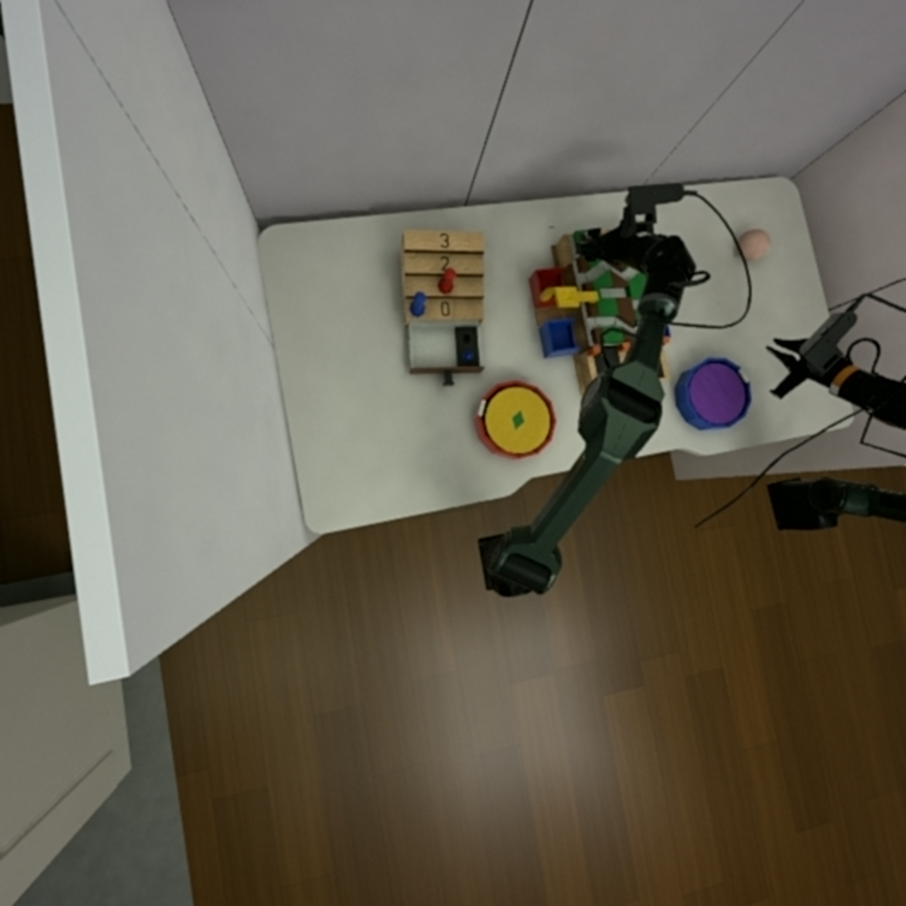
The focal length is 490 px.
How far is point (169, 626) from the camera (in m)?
0.286
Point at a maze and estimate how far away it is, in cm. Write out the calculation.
Position in the image: (579, 330)
Endpoints: (536, 322), (598, 309)
Size in pixels = √((598 − 536)² + (322 − 309)²) = 63 px
Real size ≈ 12.4 cm
Depth = focal length × real size ÷ size in pixels = 490 × 12.4 ÷ 63 = 96.4 cm
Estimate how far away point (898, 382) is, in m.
0.785
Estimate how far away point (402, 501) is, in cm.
91.9
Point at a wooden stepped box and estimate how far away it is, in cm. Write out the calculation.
Position in the image: (457, 333)
Endpoints: (403, 307), (483, 307)
Size in pixels = 483 − 403 = 80 px
Real size ≈ 15.2 cm
Depth = focal length × real size ÷ size in pixels = 490 × 15.2 ÷ 80 = 93.1 cm
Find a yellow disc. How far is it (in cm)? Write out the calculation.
Position in the image: (520, 429)
Endpoints: (517, 387), (517, 452)
Size in pixels = 452 − 387 = 65 px
Real size ≈ 12.4 cm
Depth = focal length × real size ÷ size in pixels = 490 × 12.4 ÷ 65 = 93.5 cm
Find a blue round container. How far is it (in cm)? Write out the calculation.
Position in the image: (685, 409)
Endpoints: (673, 394), (751, 394)
Size in pixels = 751 − 673 = 78 px
Real size ≈ 16.1 cm
Depth = focal length × real size ÷ size in pixels = 490 × 16.1 ÷ 78 = 101.1 cm
